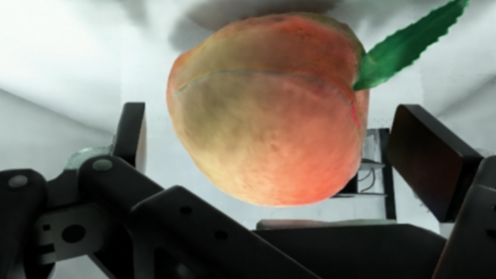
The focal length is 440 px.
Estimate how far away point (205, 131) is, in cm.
14.8
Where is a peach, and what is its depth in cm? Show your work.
Location: (234, 117)
Endpoints: (317, 13), (336, 192)
Apparent span = √((336 - 317)² + (192 - 13)²) = 180 px
Actual span ≈ 6.2 cm
Depth = focal length × actual span / apparent span = 440 × 6.2 / 180 = 15.2 cm
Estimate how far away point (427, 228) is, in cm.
107.7
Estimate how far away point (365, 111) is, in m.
0.169
